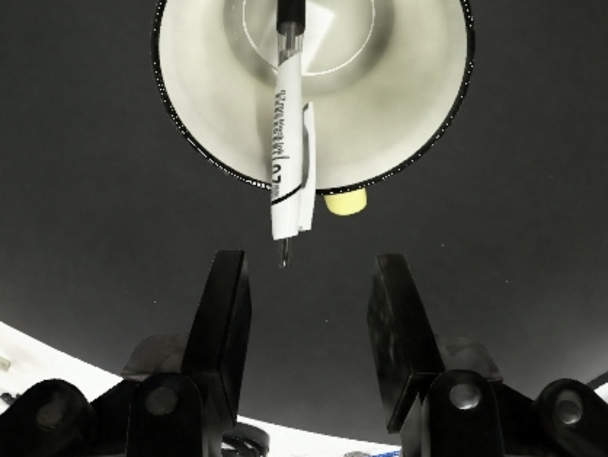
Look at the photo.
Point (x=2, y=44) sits 15.8 cm from the camera.
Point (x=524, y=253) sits 27.8 cm from the camera.
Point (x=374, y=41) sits 16.6 cm from the camera.
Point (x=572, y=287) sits 31.4 cm from the camera.
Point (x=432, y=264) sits 28.3 cm from the camera.
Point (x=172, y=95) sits 10.7 cm from the camera.
